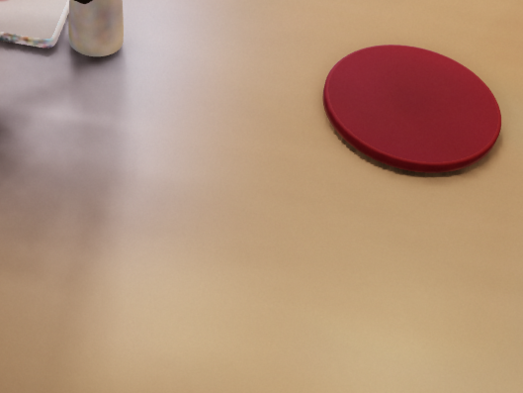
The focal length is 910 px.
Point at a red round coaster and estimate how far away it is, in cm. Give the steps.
Pixel: (418, 126)
Opposite edges: (326, 80), (498, 137)
Apparent size = √((498 − 326)² + (137 − 80)²) = 181 px
True size ≈ 8.8 cm
Distance = focal length × true size / apparent size = 910 × 8.8 / 181 = 44.2 cm
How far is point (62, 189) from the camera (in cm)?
40.0
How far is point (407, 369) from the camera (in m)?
0.356
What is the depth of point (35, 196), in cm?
39.6
